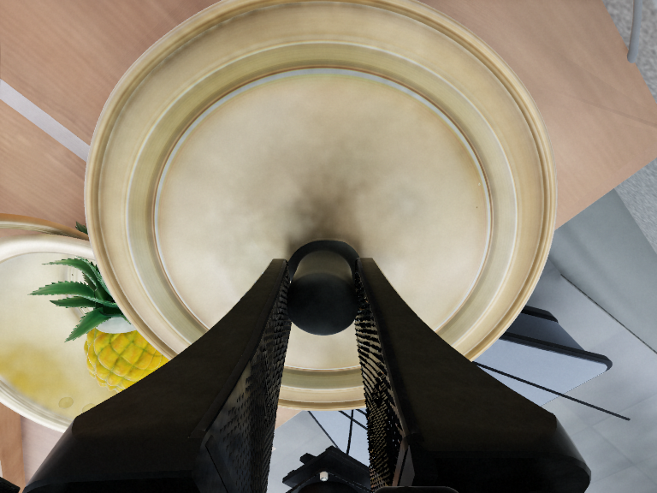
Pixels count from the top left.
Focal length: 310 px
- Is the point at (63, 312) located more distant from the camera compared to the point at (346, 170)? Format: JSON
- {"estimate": true}
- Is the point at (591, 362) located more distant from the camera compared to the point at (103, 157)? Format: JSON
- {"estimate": true}
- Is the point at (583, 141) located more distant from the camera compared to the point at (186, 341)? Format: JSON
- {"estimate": true}
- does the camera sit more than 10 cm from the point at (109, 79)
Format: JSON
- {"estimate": true}
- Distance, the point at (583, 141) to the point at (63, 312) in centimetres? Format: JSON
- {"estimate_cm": 39.7}
